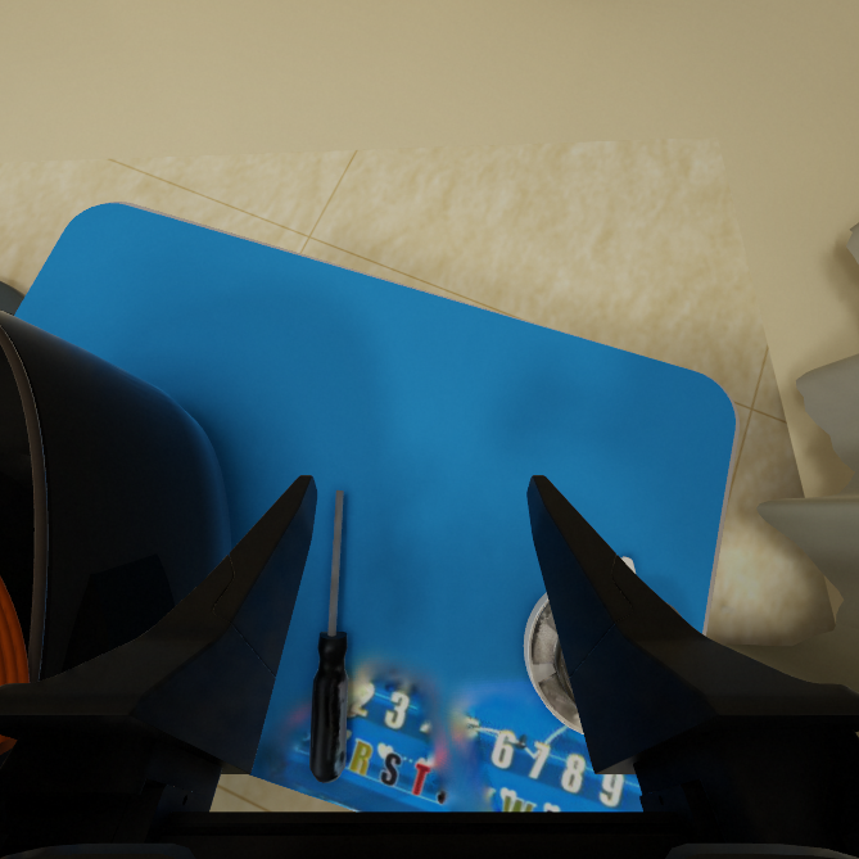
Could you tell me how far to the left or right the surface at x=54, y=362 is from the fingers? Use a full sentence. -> Relative to the jaws, the side-to-side position of the surface at x=54, y=362 is 6.5 in left.
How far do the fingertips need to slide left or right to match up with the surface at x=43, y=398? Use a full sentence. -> To line the gripper up with the surface at x=43, y=398, it needs to move 6.1 in left.
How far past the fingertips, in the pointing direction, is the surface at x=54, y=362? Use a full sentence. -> The axial distance from the jaws to the surface at x=54, y=362 is 2.5 in.
